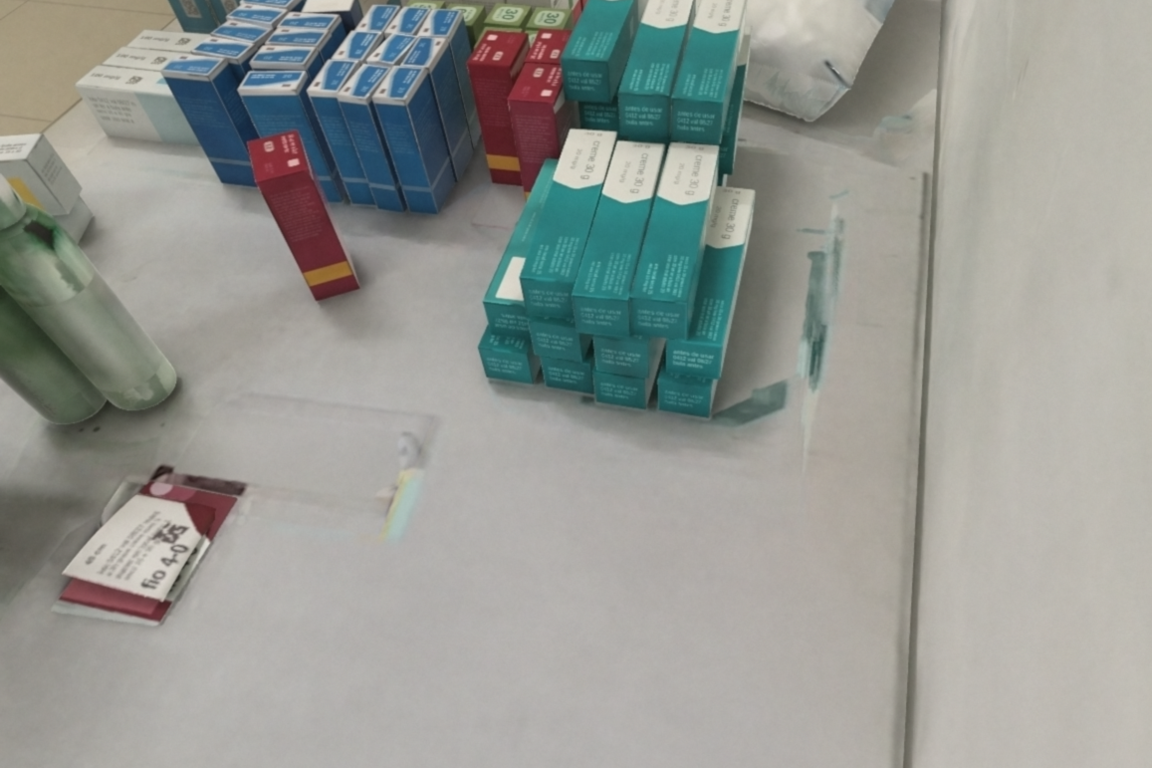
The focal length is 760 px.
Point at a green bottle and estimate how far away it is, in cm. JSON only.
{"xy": [125, 350], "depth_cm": 47.6}
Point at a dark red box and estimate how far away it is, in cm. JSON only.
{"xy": [311, 210], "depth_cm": 51.4}
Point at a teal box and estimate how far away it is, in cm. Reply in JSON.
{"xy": [679, 277], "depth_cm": 44.0}
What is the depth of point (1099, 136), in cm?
28.7
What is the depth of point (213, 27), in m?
0.736
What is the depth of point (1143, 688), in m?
0.186
